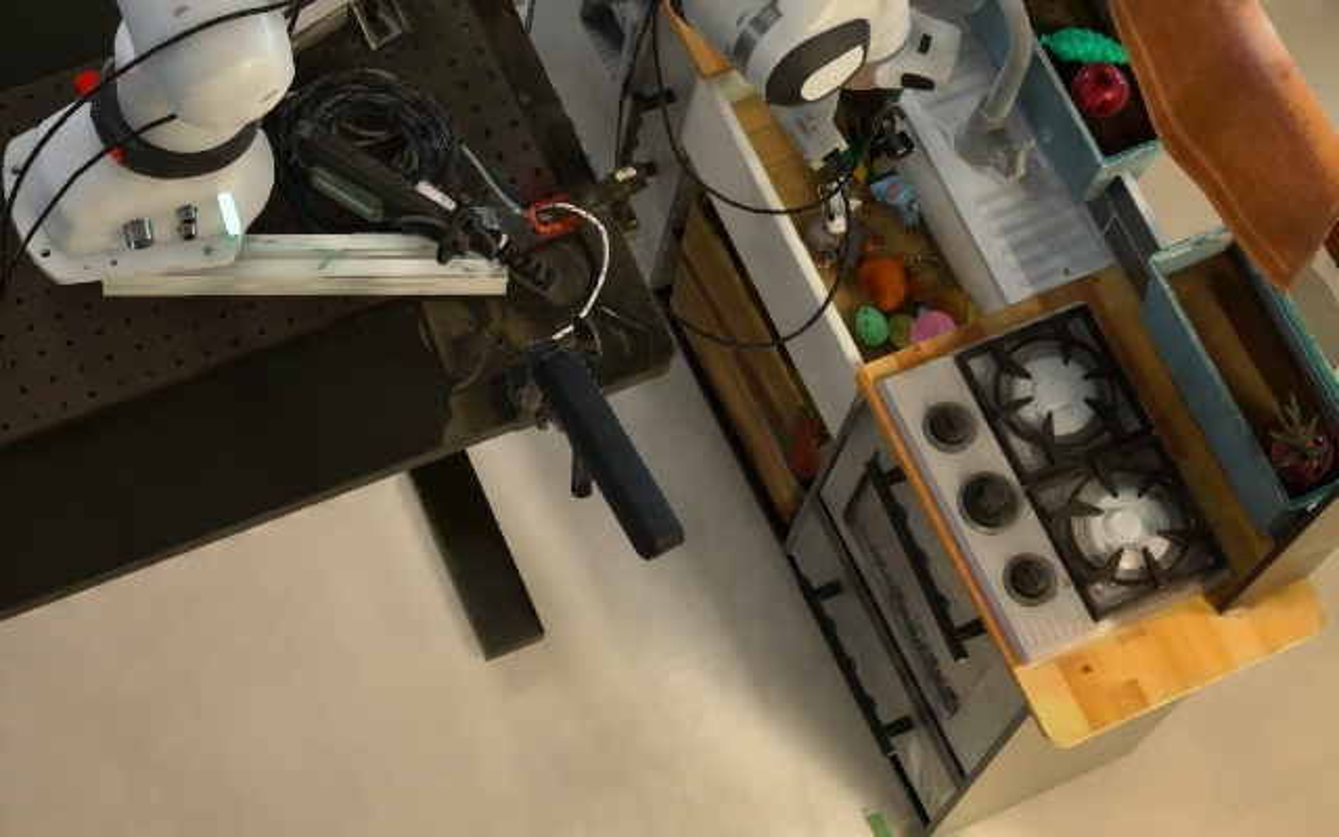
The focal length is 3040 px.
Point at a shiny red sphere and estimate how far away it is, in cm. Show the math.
Pixel: (1088, 84)
Edge pixels: (1077, 74), (1122, 104)
Apparent span = √((1122 - 1077)² + (104 - 74)²) = 54 px
True span ≈ 4.9 cm
Distance = focal length · true span / apparent span = 3040 · 4.9 / 54 = 275.9 cm
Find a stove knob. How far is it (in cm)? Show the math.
Pixel: (986, 503)
Edge pixels: (962, 502), (1016, 502)
Apparent span = 1016 - 962 = 54 px
True span ≈ 4.8 cm
Distance = focal length · true span / apparent span = 3040 · 4.8 / 54 = 270.2 cm
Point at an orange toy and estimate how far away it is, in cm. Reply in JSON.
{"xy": [888, 283], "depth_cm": 286.8}
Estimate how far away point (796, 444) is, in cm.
308.9
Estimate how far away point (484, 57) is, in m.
2.700
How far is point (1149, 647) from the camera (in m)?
2.726
